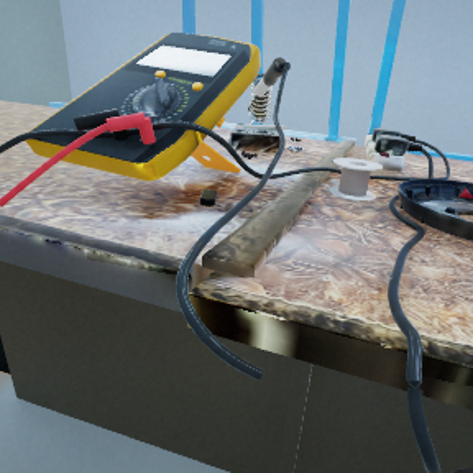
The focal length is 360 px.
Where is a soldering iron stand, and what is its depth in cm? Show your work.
Location: (268, 142)
Edges: (253, 150), (263, 73)
Size in pixels = sqrt((263 - 253)^2 + (150 - 73)^2) = 78 px
Physical size: about 12.1 cm
Depth = focal length * physical size / size in pixels = 360 * 12.1 / 78 = 55.8 cm
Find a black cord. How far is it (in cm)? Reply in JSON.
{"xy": [416, 367], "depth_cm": 15.1}
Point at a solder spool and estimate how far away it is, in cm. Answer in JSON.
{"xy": [355, 178], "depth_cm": 39.6}
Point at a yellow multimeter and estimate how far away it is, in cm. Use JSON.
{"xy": [176, 81], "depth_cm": 35.0}
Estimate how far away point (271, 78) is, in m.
0.55
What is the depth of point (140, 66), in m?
0.37
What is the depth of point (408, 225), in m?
0.33
